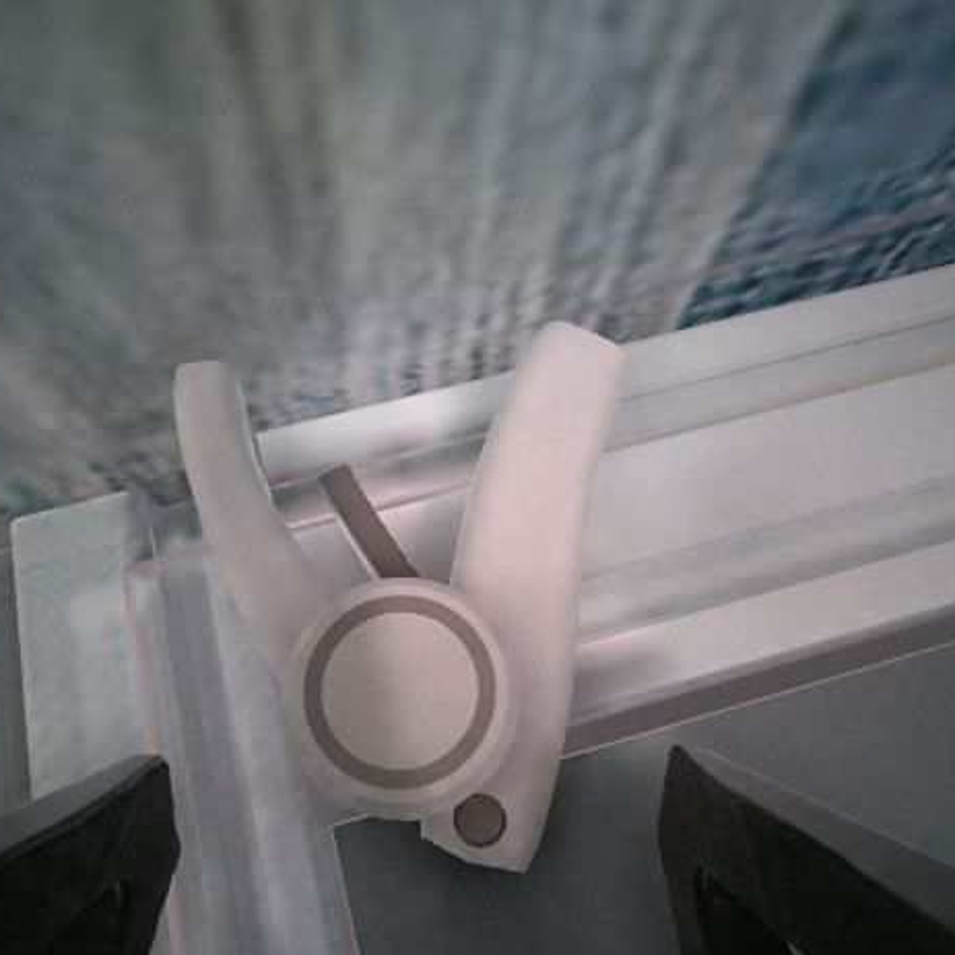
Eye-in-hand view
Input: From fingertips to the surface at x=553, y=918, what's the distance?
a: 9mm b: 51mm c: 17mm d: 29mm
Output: d
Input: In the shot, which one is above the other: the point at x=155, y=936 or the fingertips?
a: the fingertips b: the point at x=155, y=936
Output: a
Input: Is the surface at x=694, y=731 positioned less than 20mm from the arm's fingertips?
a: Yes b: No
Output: b
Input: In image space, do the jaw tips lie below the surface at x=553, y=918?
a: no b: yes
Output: a
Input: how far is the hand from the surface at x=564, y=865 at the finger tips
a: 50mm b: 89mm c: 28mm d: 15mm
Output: c
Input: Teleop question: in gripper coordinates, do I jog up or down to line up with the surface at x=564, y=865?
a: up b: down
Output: b
